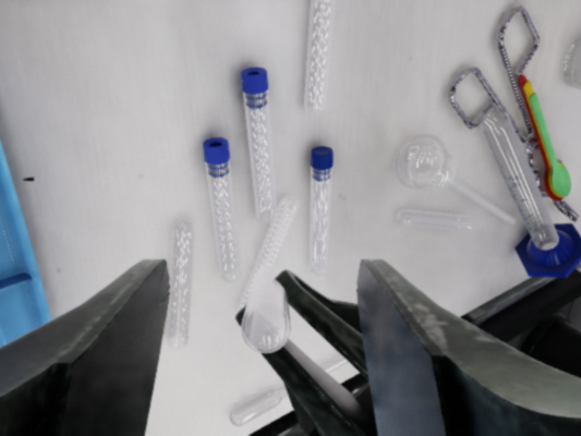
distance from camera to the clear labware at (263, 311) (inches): 5.1
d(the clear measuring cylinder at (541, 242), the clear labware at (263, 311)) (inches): 16.0
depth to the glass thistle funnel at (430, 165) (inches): 15.0
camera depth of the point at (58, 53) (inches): 8.8
